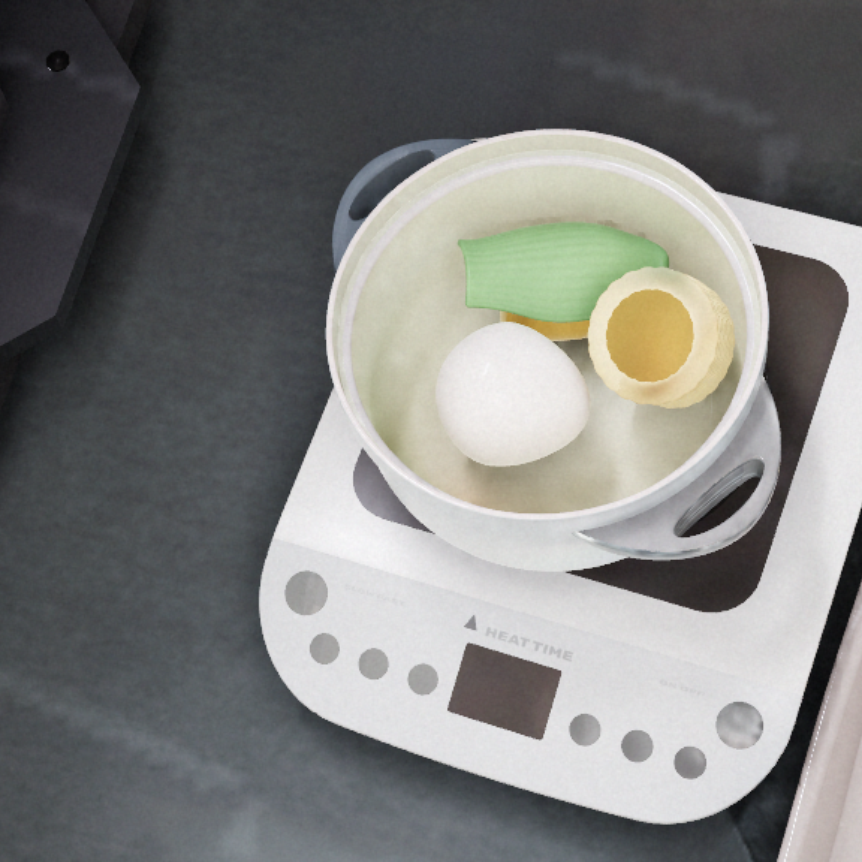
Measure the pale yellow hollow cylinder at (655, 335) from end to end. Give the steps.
True size ≈ 3.9 cm
Opposite edges: (589, 326), (733, 347)
Apparent size = √((733 − 589)² + (347 − 326)²) = 146 px
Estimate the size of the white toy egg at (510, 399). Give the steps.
True size ≈ 4.0 cm
Opposite edges: (456, 345), (559, 448)
Apparent size = √((559 − 456)² + (448 − 345)²) = 146 px
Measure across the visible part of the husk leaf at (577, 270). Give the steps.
True size ≈ 5.8 cm
Opposite edges: (467, 283), (668, 260)
Apparent size = √((668 − 467)² + (283 − 260)²) = 202 px
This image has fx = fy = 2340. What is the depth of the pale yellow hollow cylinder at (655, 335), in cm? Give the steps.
Depth = focal length × true size ÷ apparent size = 2340 × 3.9 ÷ 146 = 62.5 cm
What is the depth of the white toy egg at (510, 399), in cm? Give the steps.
Depth = focal length × true size ÷ apparent size = 2340 × 4.0 ÷ 146 = 64.1 cm
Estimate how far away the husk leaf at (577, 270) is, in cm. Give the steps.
Depth = focal length × true size ÷ apparent size = 2340 × 5.8 ÷ 202 = 67.2 cm
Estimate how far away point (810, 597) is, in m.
0.637
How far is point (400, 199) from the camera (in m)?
0.648
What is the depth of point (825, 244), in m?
0.683
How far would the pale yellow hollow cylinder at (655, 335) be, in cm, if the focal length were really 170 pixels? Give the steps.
Depth = focal length × true size ÷ apparent size = 170 × 3.9 ÷ 146 = 4.5 cm
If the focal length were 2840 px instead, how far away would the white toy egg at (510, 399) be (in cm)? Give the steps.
Depth = focal length × true size ÷ apparent size = 2840 × 4.0 ÷ 146 = 77.8 cm
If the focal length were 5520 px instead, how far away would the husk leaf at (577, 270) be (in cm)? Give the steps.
Depth = focal length × true size ÷ apparent size = 5520 × 5.8 ÷ 202 = 158.5 cm
